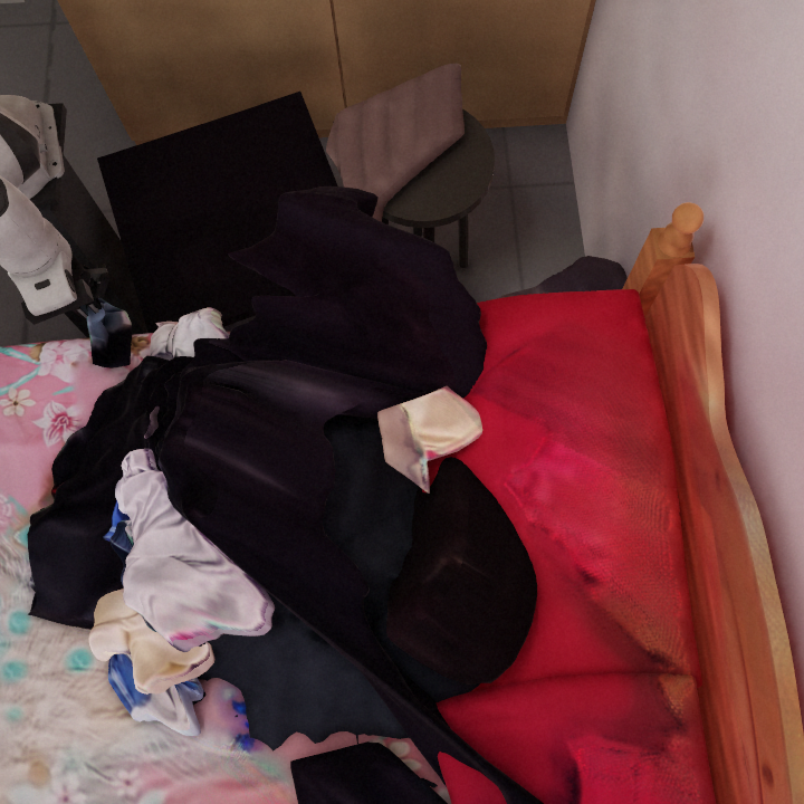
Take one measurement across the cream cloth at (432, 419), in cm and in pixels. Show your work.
Physical size ~ 14.8 cm
Opposite edges: (391, 466), (456, 393)
Size in the image = sqrt((456 - 391)**2 + (466 - 393)**2) = 98 px
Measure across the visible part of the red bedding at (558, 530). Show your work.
Physical size ~ 56.0 cm
Opposite edges: (529, 293), (577, 674)
Size in the image = sqrt((577 - 529)**2 + (674 - 293)**2) = 384 px
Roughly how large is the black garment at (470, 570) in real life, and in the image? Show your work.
Physical size ~ 26.3 cm
Opposite edges: (441, 675), (492, 493)
Size in the image = sqrt((492 - 441)**2 + (675 - 493)**2) = 189 px
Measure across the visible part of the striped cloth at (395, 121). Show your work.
Physical size ~ 17.8 cm
Opposite edges: (369, 97), (434, 158)
Size in the image = sqrt((434 - 369)**2 + (158 - 97)**2) = 89 px
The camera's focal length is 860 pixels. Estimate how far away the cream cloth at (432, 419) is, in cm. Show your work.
Distance from the camera = focal length * physical size / size in the image = 860 * 14.8 / 98 = 129.9 cm
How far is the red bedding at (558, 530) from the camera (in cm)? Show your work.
Distance from the camera = focal length * physical size / size in the image = 860 * 56.0 / 384 = 125.4 cm
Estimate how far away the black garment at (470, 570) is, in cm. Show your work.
Distance from the camera = focal length * physical size / size in the image = 860 * 26.3 / 189 = 119.7 cm
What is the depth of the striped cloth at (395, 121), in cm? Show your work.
Distance from the camera = focal length * physical size / size in the image = 860 * 17.8 / 89 = 172.0 cm
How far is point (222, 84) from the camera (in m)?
1.989
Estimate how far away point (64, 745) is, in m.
1.250
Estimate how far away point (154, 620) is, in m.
1.088
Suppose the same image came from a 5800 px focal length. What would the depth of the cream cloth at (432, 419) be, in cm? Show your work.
Distance from the camera = focal length * physical size / size in the image = 5800 * 14.8 / 98 = 875.9 cm
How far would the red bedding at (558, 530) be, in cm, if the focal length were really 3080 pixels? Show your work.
Distance from the camera = focal length * physical size / size in the image = 3080 * 56.0 / 384 = 449.2 cm
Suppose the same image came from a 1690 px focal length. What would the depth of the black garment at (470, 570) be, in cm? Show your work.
Distance from the camera = focal length * physical size / size in the image = 1690 * 26.3 / 189 = 235.2 cm
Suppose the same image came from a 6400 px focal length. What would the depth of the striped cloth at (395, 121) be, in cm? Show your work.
Distance from the camera = focal length * physical size / size in the image = 6400 * 17.8 / 89 = 1280.0 cm
